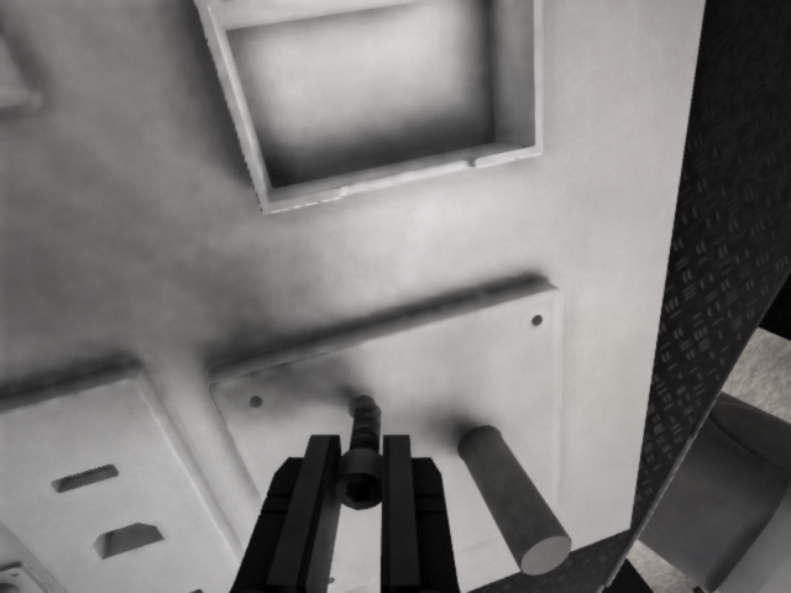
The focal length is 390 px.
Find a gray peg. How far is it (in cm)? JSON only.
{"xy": [513, 517], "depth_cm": 11.0}
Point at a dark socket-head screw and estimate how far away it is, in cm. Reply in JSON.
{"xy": [366, 493], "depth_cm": 9.8}
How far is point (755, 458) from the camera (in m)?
0.312
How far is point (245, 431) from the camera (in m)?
0.117
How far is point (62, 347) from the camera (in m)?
0.103
